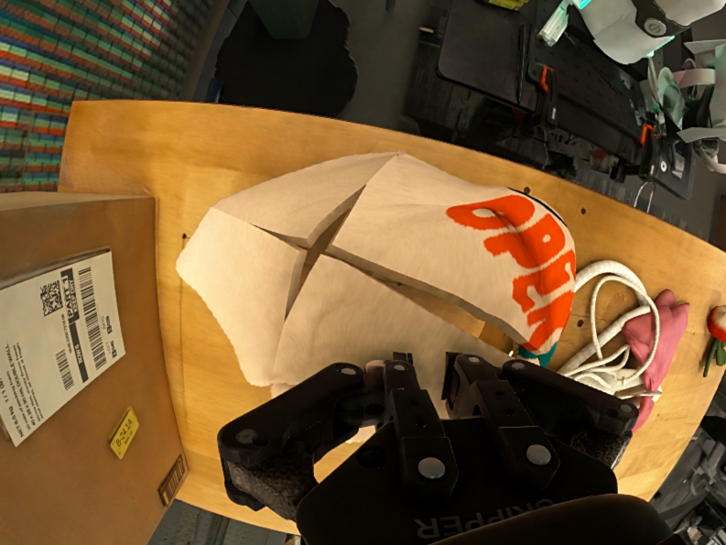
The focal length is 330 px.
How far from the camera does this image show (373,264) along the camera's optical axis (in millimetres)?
146

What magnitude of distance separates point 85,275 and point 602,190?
159.6 centimetres

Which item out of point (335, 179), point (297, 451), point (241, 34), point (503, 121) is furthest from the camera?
point (503, 121)

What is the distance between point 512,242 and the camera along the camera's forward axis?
17.1 cm

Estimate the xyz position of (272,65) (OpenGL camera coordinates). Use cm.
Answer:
(-31.2, 70.6, -95.0)

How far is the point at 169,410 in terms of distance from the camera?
349mm

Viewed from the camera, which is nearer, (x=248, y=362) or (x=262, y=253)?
(x=262, y=253)

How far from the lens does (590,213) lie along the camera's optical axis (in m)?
0.305

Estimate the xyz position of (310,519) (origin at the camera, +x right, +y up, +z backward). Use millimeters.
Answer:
(-11, -52, -56)

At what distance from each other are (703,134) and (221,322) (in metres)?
0.689

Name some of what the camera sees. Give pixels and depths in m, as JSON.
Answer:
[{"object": "cream cloth", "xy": [450, 245], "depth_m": 0.151}, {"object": "headset", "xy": [667, 100], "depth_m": 0.306}, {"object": "thick white rope", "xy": [626, 273], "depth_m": 0.306}, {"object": "plush radish toy", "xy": [721, 328], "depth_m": 0.297}]

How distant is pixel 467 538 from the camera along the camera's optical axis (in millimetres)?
33

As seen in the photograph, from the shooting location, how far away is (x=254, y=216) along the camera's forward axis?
175 mm

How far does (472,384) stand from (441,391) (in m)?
0.035

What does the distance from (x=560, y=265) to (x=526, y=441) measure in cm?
11.8

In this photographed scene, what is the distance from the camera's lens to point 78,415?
0.186 m

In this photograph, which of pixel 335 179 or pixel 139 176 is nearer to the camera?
pixel 335 179

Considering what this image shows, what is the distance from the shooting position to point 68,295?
178mm
